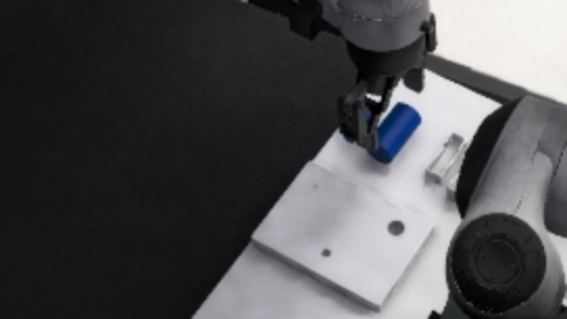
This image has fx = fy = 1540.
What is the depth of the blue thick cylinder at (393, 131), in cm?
156.4
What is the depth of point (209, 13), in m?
1.73
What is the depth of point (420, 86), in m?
1.57
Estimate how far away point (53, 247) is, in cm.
154.4
